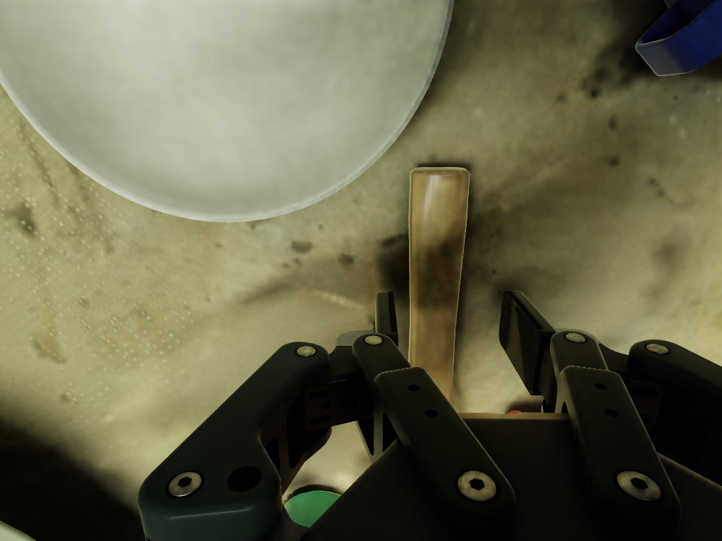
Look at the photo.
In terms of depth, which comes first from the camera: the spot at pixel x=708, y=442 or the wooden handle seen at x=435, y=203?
the spot at pixel x=708, y=442

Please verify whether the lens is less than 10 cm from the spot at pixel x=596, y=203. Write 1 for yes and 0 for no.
0

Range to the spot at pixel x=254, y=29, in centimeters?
16.8 cm

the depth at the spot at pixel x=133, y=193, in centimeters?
14.6 cm

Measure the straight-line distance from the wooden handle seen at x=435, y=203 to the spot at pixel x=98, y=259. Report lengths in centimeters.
15.6 cm

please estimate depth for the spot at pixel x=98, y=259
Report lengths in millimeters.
208 mm

